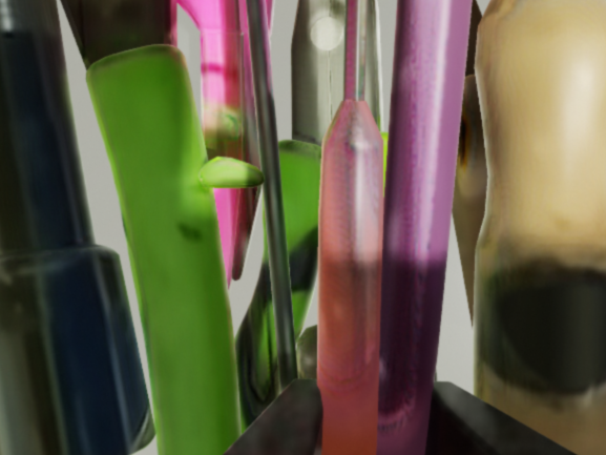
Depth-wise, of the surface at [230, 418] and the surface at [437, 313], the nearer is the surface at [437, 313].
The distance from the camera to the dark metallic stepped cylinder @ [51, 280] is 0.109 metres.
Of the two, the surface at [367, 407] and the surface at [479, 158], the farther is the surface at [479, 158].
The camera's distance to the surface at [60, 111] comes out to 0.119 metres.
The surface at [32, 266] appears at a camera distance of 0.108 metres.
The surface at [603, 24] sits 0.105 metres from the camera.
